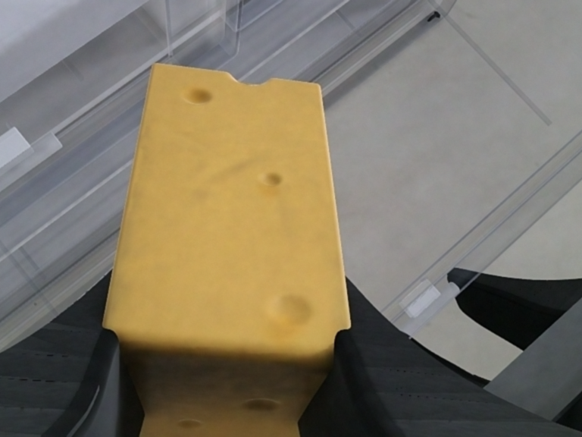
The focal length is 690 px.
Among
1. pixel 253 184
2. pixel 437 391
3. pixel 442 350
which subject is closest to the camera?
pixel 437 391

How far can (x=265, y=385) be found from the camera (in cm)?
10.0

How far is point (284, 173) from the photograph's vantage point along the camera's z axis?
11.7 centimetres

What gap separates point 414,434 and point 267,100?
0.274 feet

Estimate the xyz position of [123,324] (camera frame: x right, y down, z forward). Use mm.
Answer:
(-22, 14, 89)

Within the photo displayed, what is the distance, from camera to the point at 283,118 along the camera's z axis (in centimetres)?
12.9

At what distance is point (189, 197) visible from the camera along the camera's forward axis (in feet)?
0.357

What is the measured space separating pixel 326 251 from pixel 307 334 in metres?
0.016

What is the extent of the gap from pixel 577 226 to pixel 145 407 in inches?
13.73

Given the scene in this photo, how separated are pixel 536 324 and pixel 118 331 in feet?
0.612

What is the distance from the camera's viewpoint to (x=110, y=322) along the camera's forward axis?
8.8 centimetres

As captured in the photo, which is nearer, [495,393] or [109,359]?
[109,359]

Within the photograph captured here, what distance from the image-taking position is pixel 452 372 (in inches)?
3.25

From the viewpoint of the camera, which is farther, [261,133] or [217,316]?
[261,133]

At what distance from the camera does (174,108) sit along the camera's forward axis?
4.99 inches

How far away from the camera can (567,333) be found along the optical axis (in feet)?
0.468

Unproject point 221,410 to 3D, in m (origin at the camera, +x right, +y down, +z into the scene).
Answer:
(-0.011, 0.031, 0.112)
